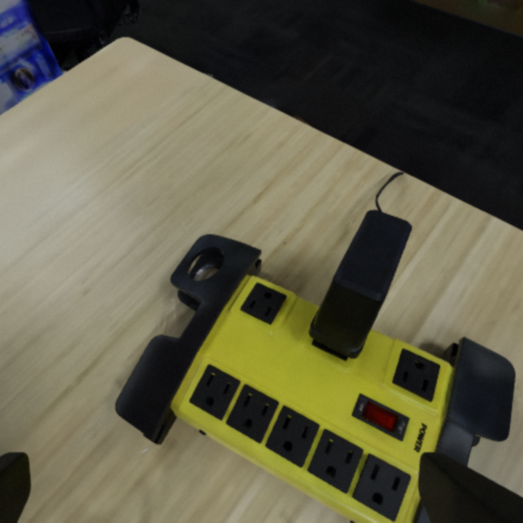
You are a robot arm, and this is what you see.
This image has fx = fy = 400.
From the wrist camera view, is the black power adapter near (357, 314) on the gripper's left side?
No
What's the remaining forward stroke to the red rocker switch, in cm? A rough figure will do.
15 cm
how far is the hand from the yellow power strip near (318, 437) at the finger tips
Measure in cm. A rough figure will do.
18 cm
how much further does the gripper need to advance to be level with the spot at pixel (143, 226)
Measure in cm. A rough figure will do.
31 cm
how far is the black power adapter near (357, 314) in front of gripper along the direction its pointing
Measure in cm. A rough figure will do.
14 cm
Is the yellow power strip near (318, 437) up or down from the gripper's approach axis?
Down
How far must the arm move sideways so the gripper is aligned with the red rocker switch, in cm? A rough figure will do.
Right by 10 cm
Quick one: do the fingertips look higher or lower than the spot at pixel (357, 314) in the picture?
Lower
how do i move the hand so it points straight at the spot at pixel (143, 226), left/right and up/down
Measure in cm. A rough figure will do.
Left by 9 cm and up by 4 cm
